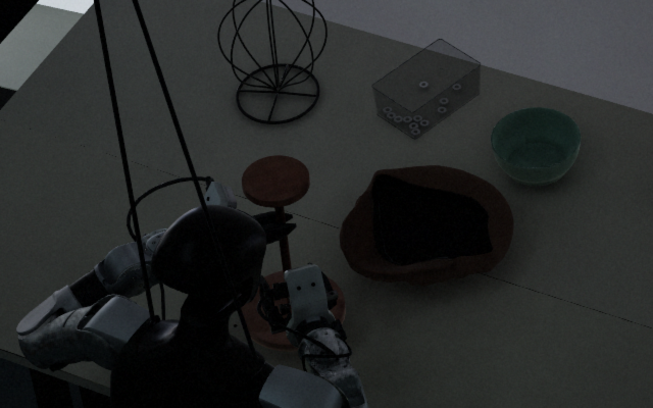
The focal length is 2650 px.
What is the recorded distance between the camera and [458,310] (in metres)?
3.684

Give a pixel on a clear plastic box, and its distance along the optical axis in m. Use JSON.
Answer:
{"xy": [434, 68], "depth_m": 4.032}

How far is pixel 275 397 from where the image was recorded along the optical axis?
3.187 m

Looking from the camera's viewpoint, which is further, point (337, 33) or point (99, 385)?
point (337, 33)

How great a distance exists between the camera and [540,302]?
3682 mm

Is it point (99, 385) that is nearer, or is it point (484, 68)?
point (99, 385)

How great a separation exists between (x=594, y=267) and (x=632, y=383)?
0.222 metres

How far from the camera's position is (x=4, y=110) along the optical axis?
4063 mm

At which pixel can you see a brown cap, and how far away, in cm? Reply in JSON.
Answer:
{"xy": [415, 207], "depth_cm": 380.9}

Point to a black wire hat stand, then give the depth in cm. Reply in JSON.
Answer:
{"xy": [273, 65], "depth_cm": 403.0}

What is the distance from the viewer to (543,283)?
3708 mm

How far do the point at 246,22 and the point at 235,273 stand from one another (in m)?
1.107

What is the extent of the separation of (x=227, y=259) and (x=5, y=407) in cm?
165.7

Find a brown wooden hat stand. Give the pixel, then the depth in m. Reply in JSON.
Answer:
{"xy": [275, 175], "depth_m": 3.466}

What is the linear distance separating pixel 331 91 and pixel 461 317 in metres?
0.519

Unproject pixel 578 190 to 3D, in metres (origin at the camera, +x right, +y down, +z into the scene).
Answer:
(0.364, -0.020, 3.834)

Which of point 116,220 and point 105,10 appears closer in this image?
point 116,220

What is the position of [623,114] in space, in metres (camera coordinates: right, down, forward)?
(0.442, -0.133, 3.939)

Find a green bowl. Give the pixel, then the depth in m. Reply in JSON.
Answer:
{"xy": [530, 143], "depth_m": 3.898}

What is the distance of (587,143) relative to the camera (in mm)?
3902

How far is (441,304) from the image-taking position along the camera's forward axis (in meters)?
3.695

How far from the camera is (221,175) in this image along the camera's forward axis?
3918mm
